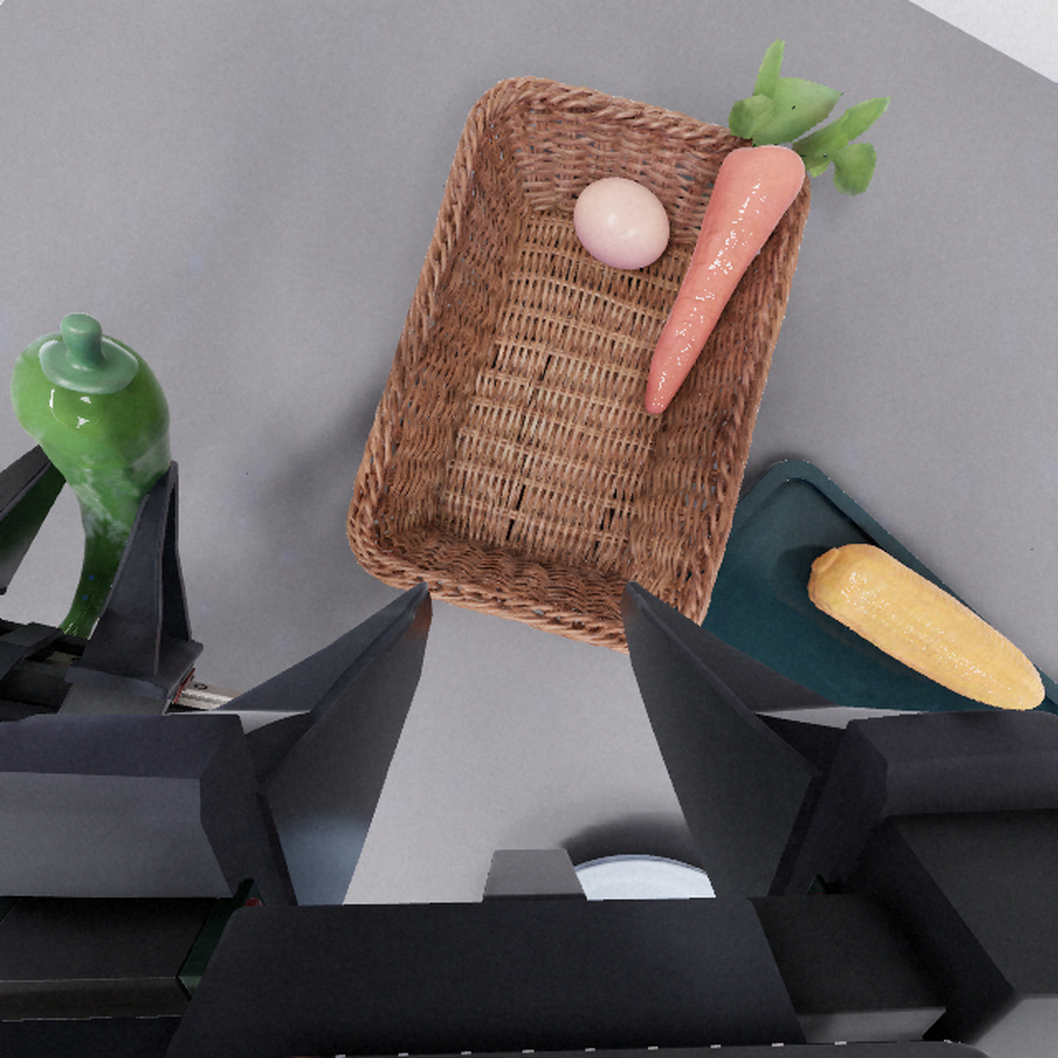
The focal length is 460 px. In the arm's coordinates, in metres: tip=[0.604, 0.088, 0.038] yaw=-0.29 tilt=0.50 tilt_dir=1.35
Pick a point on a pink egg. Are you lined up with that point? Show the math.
Pink egg: pixel (627, 237)
Going straight down, the gripper lands at: (530, 575)
Gap right in the picture: about 0.057 m
Gap up in the picture: about 0.195 m
Picture right, in the arm's axes = (cos(yaw), sin(yaw)) = (cos(-0.29), sin(-0.29)) = (0.958, -0.286)
Picture up, in the arm's axes = (-sin(yaw), cos(yaw)) = (0.286, 0.958)
Move = gap right * picture right + gap up * picture up = 0.057 * (0.958, -0.286) + 0.195 * (0.286, 0.958) = (0.110, 0.171) m
Target = tip + move = (0.604, 0.088) + (0.110, 0.171) = (0.714, 0.259) m
Distance to move = sqrt(0.110^2 + 0.171^2) = 0.203 m
Lined up (within 0.02 m)? 0.203 >= 0.02, so no
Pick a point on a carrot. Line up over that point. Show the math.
Carrot: pixel (776, 114)
Going straight down, the gripper lands at: (530, 575)
Gap right in the picture: about 0.128 m
Gap up in the picture: about 0.239 m
Picture right, in the arm's axes = (cos(yaw), sin(yaw)) = (cos(-0.29), sin(-0.29)) = (0.958, -0.286)
Picture up, in the arm's axes = (-sin(yaw), cos(yaw)) = (0.286, 0.958)
Move = gap right * picture right + gap up * picture up = 0.128 * (0.958, -0.286) + 0.239 * (0.286, 0.958) = (0.191, 0.192) m
Target = tip + move = (0.604, 0.088) + (0.191, 0.192) = (0.795, 0.280) m
Distance to move = sqrt(0.191^2 + 0.192^2) = 0.271 m
Lined up already (within 0.02 m)? 0.271 >= 0.02, so no
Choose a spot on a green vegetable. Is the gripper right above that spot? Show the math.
Green vegetable: pixel (71, 382)
Going straight down, the gripper lands at: (530, 575)
Gap right in the picture: about -0.113 m
Gap up in the picture: about 0.057 m
Picture right, in the arm's axes = (cos(yaw), sin(yaw)) = (cos(-0.29), sin(-0.29)) = (0.958, -0.286)
Picture up, in the arm's axes = (-sin(yaw), cos(yaw)) = (0.286, 0.958)
Move = gap right * picture right + gap up * picture up = -0.113 * (0.958, -0.286) + 0.057 * (0.286, 0.958) = (-0.092, 0.087) m
Target = tip + move = (0.604, 0.088) + (-0.092, 0.087) = (0.512, 0.175) m
Distance to move = sqrt((-0.092)^2 + 0.087^2) = 0.127 m
Lined up (within 0.02 m)? 0.127 >= 0.02, so no
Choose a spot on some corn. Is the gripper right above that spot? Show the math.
Corn: pixel (860, 572)
Going straight down, the gripper lands at: (530, 575)
Gap right in the picture: about 0.183 m
Gap up in the picture: about 0.002 m
Picture right, in the arm's axes = (cos(yaw), sin(yaw)) = (cos(-0.29), sin(-0.29)) = (0.958, -0.286)
Picture up, in the arm's axes = (-sin(yaw), cos(yaw)) = (0.286, 0.958)
Move = gap right * picture right + gap up * picture up = 0.183 * (0.958, -0.286) + 0.002 * (0.286, 0.958) = (0.176, -0.050) m
Target = tip + move = (0.604, 0.088) + (0.176, -0.050) = (0.780, 0.038) m
Distance to move = sqrt(0.176^2 + (-0.050)^2) = 0.183 m
Lined up (within 0.02 m)? 0.183 >= 0.02, so no
